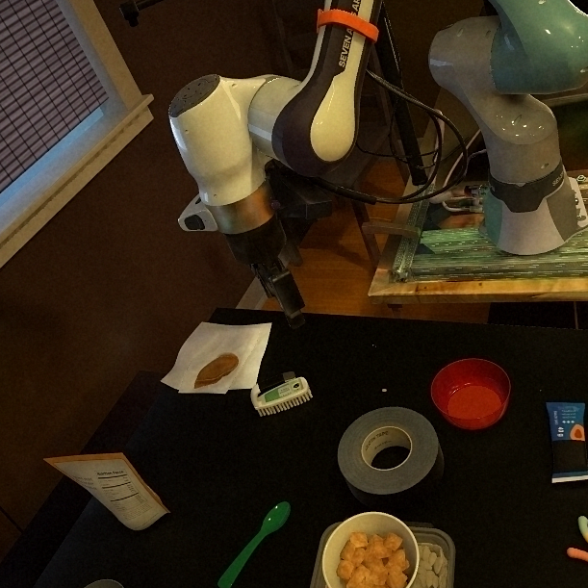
**Along the viewing direction, how far away is the red plastic bowl at (x=472, y=390)?
A: 102.2 cm
B: 62.2 cm**
A

**Of the two, the surface at (x=309, y=41) and the grey tape roll at (x=422, y=475), which one is farther back?
A: the surface at (x=309, y=41)
B: the grey tape roll at (x=422, y=475)**
A

**I'm trying to figure out if the napkins at (x=229, y=338) or the surface at (x=575, y=86) is closer to the camera. Which?
A: the surface at (x=575, y=86)
B: the napkins at (x=229, y=338)**
A

**How far away does the surface at (x=38, y=585) sit from the point where this was shot?
A: 155.7 cm
B: 102.0 cm**
B

**Compute the depth of the surface at (x=86, y=512) in camera coordinates.
A: 110.3 cm
B: 226.6 cm**
A

**For the surface at (x=272, y=110) and the surface at (x=512, y=159), which is farther from the camera?
A: the surface at (x=272, y=110)
B: the surface at (x=512, y=159)**
B

**Find the distance between the surface at (x=196, y=111) and the camera.
A: 105.3 cm
B: 69.0 cm
C: 160.5 cm**
B

**What distance separates the napkins at (x=229, y=338) from the surface at (x=512, y=159)?
A: 66.5 cm
B: 20.6 cm
C: 37.0 cm
D: 11.4 cm**
A

